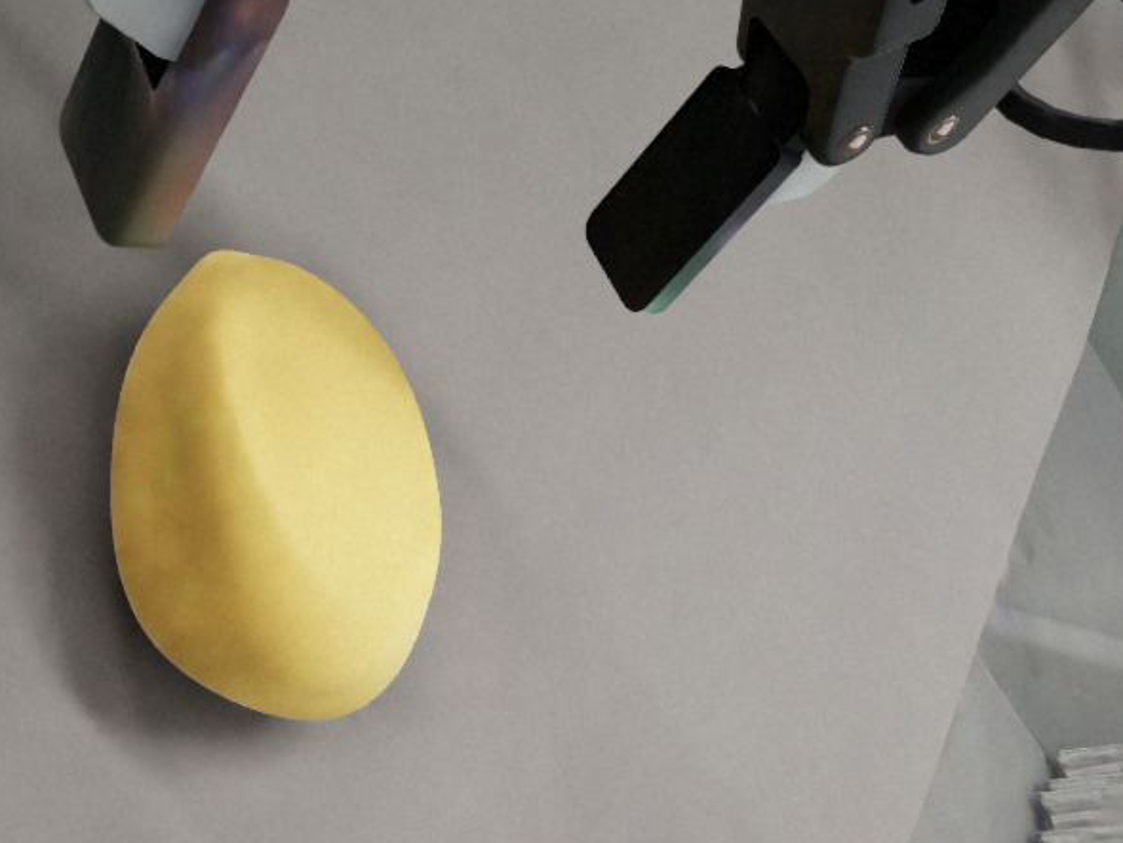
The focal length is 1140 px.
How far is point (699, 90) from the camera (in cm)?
18.3
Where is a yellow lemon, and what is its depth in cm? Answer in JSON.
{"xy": [305, 548], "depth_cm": 17.3}
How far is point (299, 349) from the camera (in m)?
0.19
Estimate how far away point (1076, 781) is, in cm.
180.8
